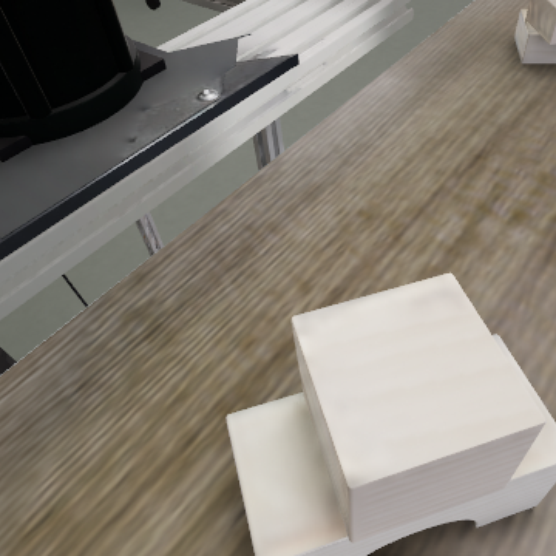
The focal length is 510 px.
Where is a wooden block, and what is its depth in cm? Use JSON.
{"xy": [402, 406], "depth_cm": 7.5}
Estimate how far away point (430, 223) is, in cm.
18.4
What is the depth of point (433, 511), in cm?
9.0
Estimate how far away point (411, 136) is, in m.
0.219
